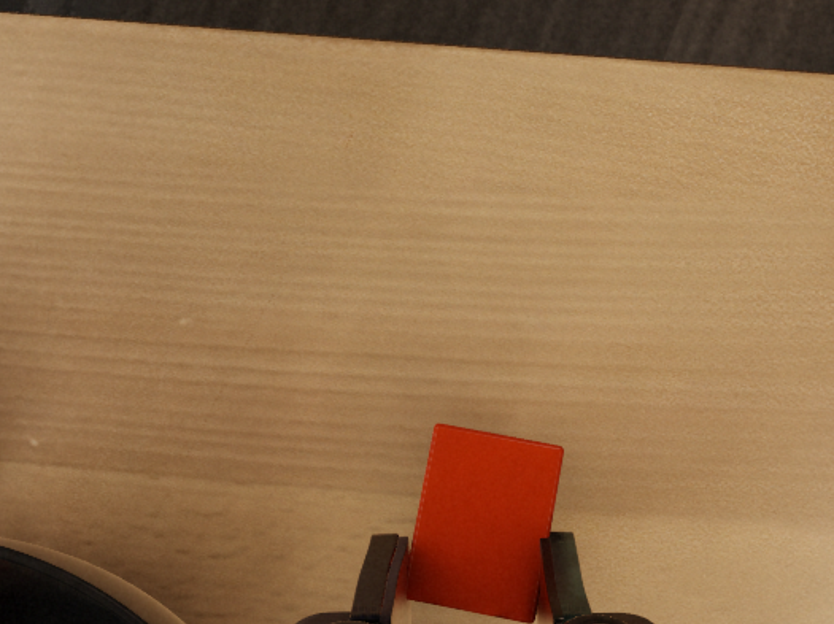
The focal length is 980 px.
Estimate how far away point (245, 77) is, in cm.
27.0
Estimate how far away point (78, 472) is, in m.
0.263
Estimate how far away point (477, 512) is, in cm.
20.1
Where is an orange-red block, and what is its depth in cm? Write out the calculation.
Location: (461, 539)
Edge pixels: (467, 611), (500, 435)
Apparent size = sqrt((500 - 467)^2 + (611 - 435)^2) = 179 px
True size: about 3.6 cm
Depth = focal length * true size / apparent size = 980 * 3.6 / 179 = 19.7 cm
